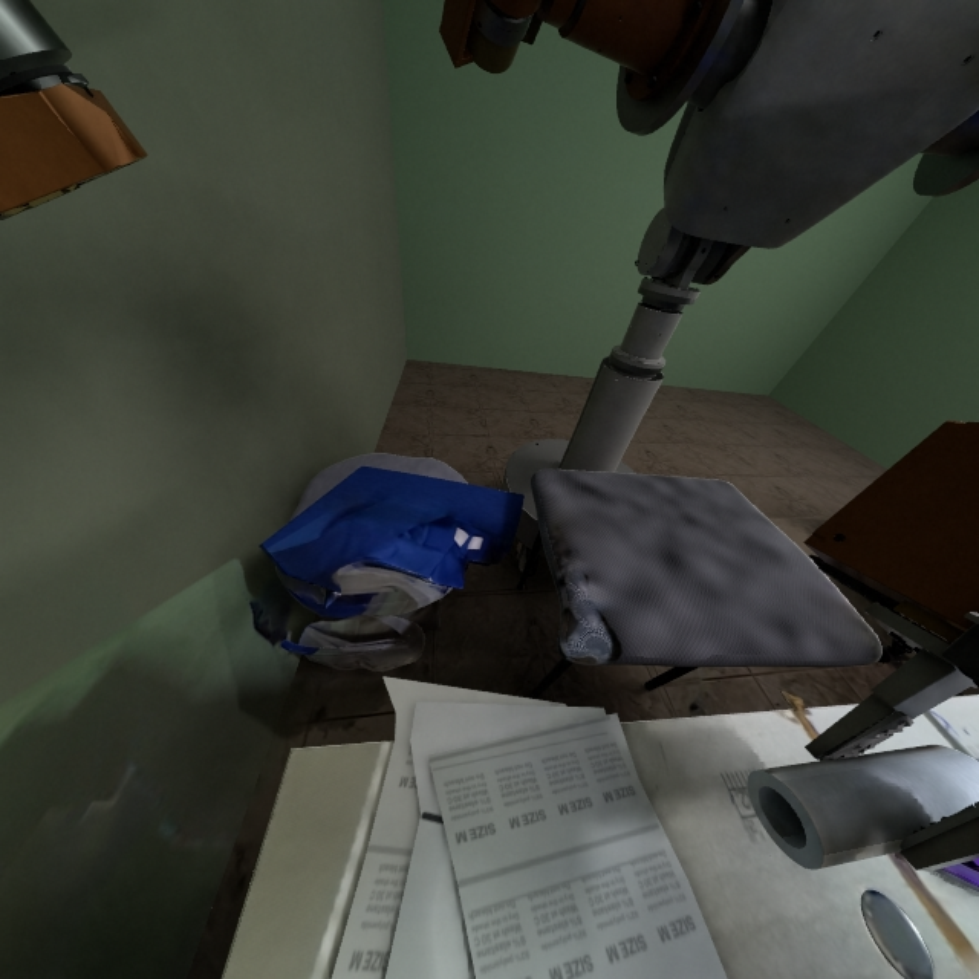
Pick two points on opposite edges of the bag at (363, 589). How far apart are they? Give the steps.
Real span ≈ 9.0 cm
Opposite edges: (363, 614), (364, 567)
Apparent span = √((364 - 363)² + (614 - 567)²) = 47 px
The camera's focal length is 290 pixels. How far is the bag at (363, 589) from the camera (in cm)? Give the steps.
Distance from the camera = focal length · real span / apparent span = 290 · 9.0 / 47 = 55.5 cm
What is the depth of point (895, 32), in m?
0.28
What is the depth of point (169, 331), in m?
0.42
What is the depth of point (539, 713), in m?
0.18
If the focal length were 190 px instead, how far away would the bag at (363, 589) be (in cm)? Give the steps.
Distance from the camera = focal length · real span / apparent span = 190 · 9.0 / 47 = 36.4 cm
